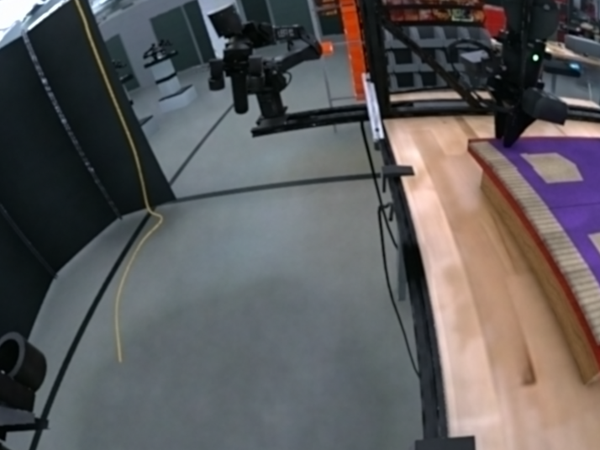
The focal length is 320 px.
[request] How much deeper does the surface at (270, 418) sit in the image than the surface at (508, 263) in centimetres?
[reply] 66.4 cm
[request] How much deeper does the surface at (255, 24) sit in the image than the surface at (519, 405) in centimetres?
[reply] 36.5 cm
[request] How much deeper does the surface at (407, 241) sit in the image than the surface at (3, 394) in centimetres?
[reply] 29.7 cm
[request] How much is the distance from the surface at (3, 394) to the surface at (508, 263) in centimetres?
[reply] 45.2 cm
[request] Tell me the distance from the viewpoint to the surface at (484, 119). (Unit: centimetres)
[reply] 61.6 cm
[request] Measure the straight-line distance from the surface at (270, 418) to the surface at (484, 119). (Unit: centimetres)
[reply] 113.3 cm
